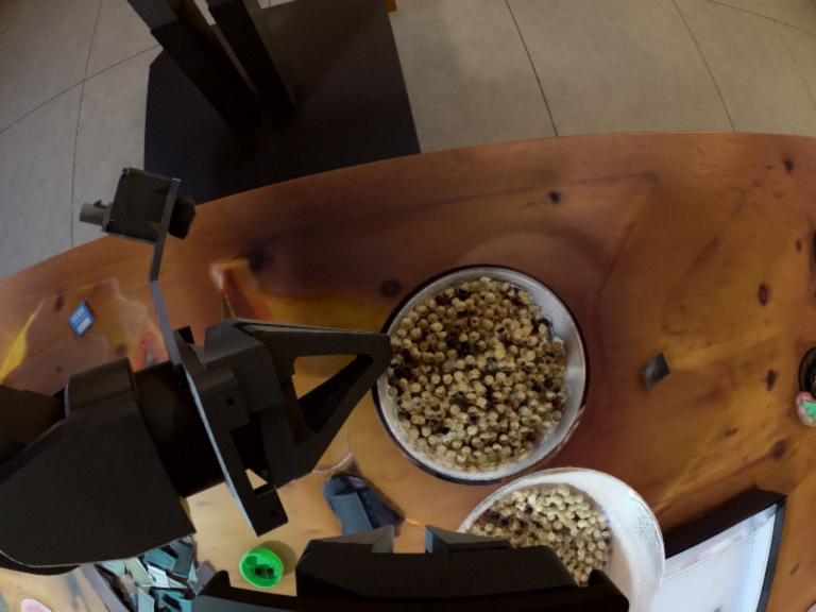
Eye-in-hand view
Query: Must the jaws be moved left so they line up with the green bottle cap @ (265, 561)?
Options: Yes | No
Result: Yes
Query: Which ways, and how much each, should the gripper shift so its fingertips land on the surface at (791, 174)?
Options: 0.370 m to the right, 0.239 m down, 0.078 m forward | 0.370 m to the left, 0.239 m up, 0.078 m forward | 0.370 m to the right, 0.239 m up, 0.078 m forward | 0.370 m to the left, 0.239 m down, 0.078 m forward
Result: 0.370 m to the right, 0.239 m up, 0.078 m forward
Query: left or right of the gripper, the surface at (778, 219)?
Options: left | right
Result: right
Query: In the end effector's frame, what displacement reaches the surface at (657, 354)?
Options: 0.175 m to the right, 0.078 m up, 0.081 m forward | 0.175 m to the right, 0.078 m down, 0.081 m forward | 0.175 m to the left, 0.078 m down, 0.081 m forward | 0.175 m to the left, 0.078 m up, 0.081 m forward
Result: 0.175 m to the right, 0.078 m up, 0.081 m forward
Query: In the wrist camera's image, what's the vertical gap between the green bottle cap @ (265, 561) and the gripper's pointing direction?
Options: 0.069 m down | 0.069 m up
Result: 0.069 m down
